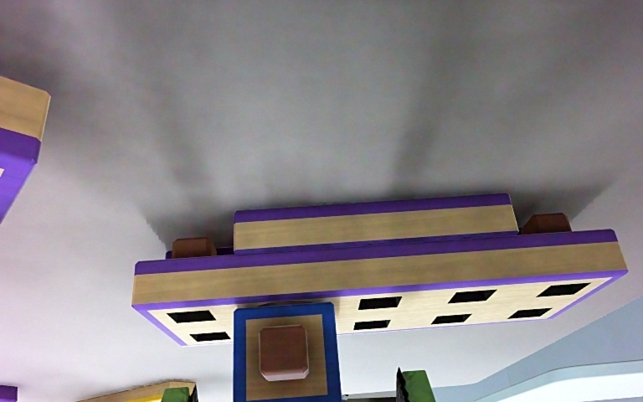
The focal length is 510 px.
Give an estimate of the overall length of the rectangular wooden toy block at x=371, y=218. [centimeters] Roughly is fine.

9 centimetres.

